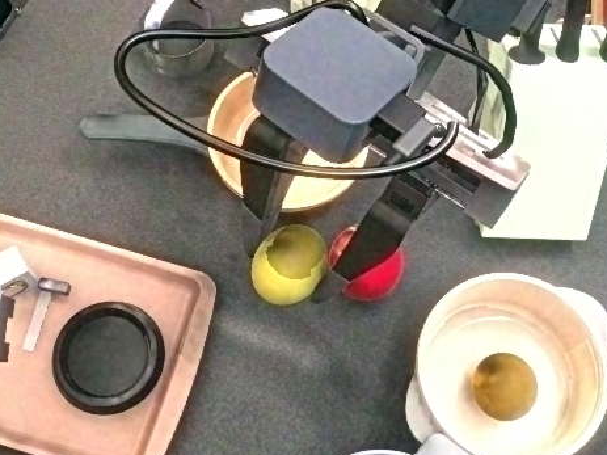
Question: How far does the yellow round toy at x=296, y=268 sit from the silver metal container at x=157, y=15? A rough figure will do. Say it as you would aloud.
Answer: Twenty-seven centimetres.

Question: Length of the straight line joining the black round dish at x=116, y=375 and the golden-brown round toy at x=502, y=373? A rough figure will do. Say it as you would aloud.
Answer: Twenty-five centimetres.

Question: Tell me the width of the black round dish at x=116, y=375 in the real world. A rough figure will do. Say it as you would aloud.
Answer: Seven centimetres.

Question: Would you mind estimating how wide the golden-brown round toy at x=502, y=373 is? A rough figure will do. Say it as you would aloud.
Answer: Four centimetres.

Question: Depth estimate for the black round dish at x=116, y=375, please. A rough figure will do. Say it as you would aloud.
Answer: Fifty-eight centimetres.

